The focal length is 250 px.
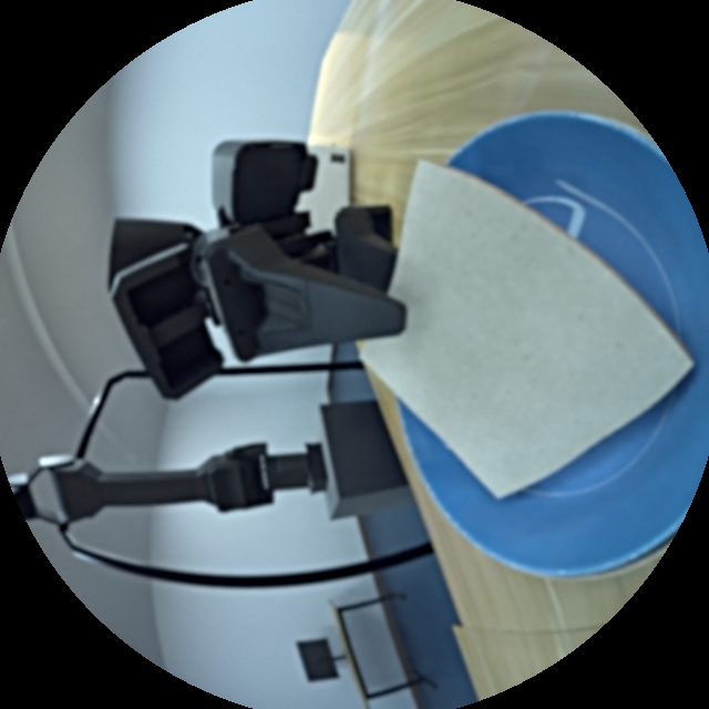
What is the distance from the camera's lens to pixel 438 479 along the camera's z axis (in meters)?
0.14

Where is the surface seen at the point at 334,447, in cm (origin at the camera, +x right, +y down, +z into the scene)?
(-2.6, 11.7, 30.7)

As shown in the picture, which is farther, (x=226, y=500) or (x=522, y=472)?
(x=226, y=500)

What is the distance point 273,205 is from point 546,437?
0.575 ft

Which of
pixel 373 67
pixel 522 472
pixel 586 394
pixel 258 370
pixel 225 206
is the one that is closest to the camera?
pixel 586 394

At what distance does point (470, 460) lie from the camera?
0.351 feet

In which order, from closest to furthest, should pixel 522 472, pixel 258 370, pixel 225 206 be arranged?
1. pixel 522 472
2. pixel 225 206
3. pixel 258 370

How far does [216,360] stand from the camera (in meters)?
0.11

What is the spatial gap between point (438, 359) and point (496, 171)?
10.0cm

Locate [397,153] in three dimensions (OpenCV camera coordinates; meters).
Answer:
(0.048, -0.228, 0.222)

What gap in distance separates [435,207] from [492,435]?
0.09m

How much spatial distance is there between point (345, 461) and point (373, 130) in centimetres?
46.8

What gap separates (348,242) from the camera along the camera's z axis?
13.1 centimetres

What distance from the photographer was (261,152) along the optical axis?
3.72 inches

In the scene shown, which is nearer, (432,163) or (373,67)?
(432,163)

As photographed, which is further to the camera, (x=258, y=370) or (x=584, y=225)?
(x=258, y=370)

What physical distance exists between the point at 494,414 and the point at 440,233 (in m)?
0.07

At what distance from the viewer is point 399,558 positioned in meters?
0.59

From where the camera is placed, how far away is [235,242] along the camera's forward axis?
0.287 ft

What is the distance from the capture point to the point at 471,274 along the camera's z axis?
0.241ft

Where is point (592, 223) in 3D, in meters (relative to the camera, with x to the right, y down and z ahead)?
(0.094, -0.052, 0.059)

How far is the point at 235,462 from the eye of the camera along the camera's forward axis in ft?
0.91
